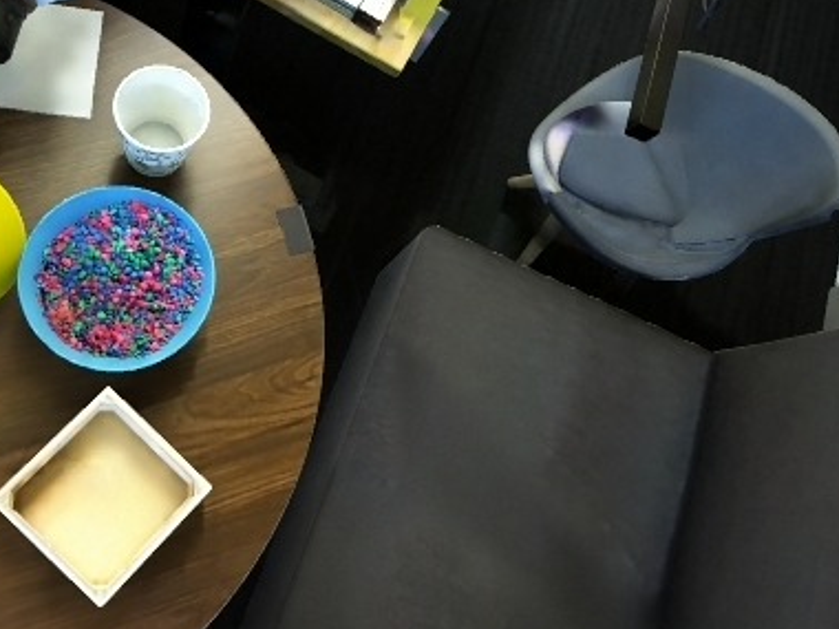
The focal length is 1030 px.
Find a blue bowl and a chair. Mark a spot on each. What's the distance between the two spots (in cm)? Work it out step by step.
Blue bowl: pixel (29, 268), depth: about 94.5 cm
Chair: pixel (729, 175), depth: about 182.0 cm
Difference in the image plane: about 90.3 cm
Depth difference = 182.0 - 94.5 = 87.5 cm
Distance = sqrt(difference in the image plane^2 + depth difference^2) = sqrt(90.3^2 + 87.5^2) = 125.7 cm
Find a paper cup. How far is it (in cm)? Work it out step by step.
Position in the image: (177, 109)
Opposite edges: (126, 156), (187, 73)
Size in the image = sqrt((187 - 126)^2 + (156 - 73)^2) = 103 px
Physical size: about 10.5 cm
Distance = focal length * physical size / size in the image = 1030 * 10.5 / 103 = 105.0 cm
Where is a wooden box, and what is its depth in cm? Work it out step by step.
Position in the image: (107, 530)
Opposite edges: (48, 443), (156, 547)
Size in the image = sqrt((156 - 48)^2 + (547 - 443)^2) = 150 px
Physical size: about 13.0 cm
Distance = focal length * physical size / size in the image = 1030 * 13.0 / 150 = 89.3 cm
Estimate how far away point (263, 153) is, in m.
1.10
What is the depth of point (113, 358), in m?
0.96
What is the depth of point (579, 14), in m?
2.60
